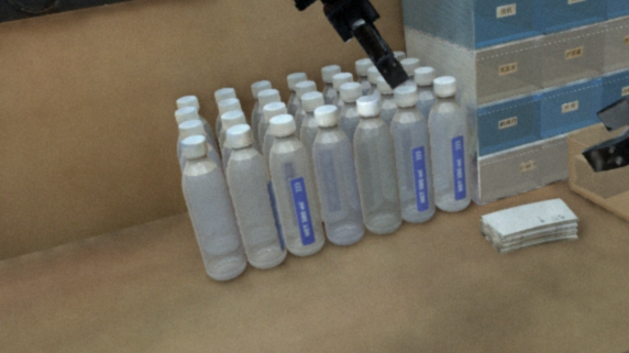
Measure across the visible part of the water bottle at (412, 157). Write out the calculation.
Actual size ≈ 17.8 cm
Opposite edges: (406, 105), (421, 222)
Size in pixels = √((421 - 406)² + (222 - 105)²) = 118 px
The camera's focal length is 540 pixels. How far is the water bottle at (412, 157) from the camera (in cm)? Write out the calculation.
Depth = focal length × actual size / size in pixels = 540 × 17.8 / 118 = 81.5 cm
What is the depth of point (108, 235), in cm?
90.5
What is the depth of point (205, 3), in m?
0.833
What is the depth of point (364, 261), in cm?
74.4
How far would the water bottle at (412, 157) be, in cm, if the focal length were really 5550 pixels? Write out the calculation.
Depth = focal length × actual size / size in pixels = 5550 × 17.8 / 118 = 837.2 cm
